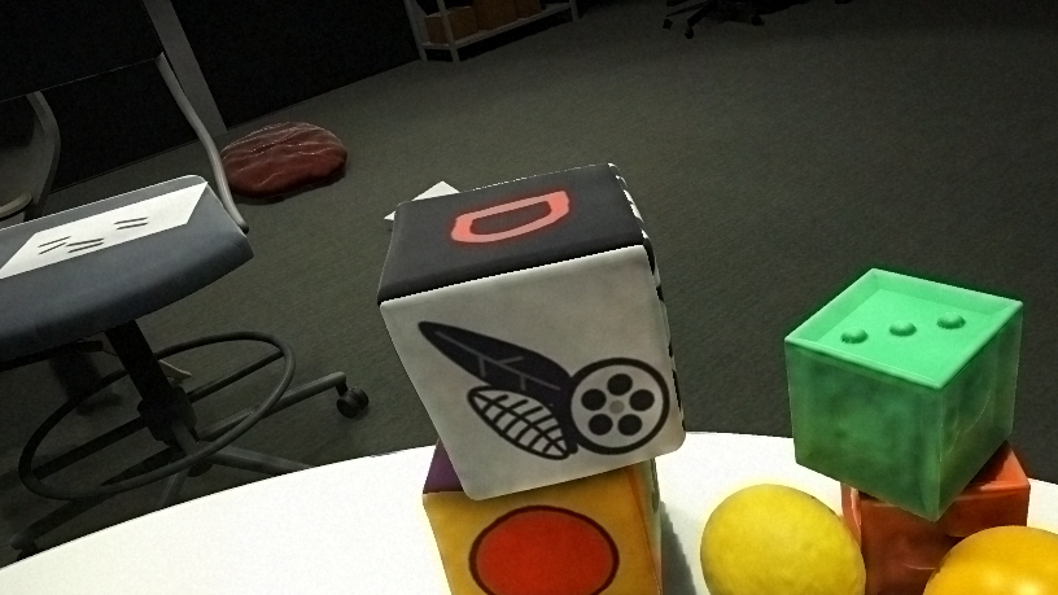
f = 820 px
Prompt: Looking at the picture, what's the actual width of the green cube at x=909, y=434 (cm)? Write numbers in words.
Response: eight centimetres

Prompt: how far away is the yellow lemon at x=770, y=541 from the chair at x=61, y=25
Give it in cm. Write numbers in words.
Response: one hundred sixty-eight centimetres

